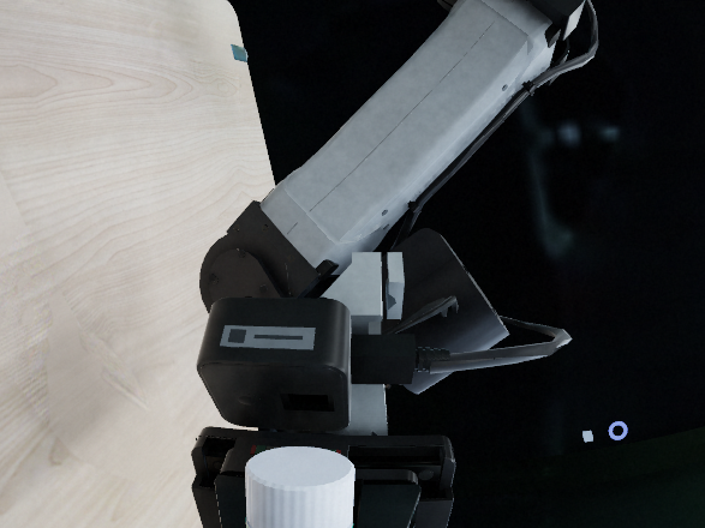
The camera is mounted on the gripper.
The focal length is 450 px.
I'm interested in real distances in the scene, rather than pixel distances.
distance from the point at (459,461) to the point at (49,514) is roughly 149.6 centimetres
The estimated depth of the point at (185,312) from the camera is 35.8 centimetres.
Judging by eye, the point at (49,514) is 19.1 centimetres from the camera.
From where the picture was taken, the point at (587,466) is about 118.1 centimetres away.
The camera sees the point at (459,461) at a depth of 146.6 centimetres.
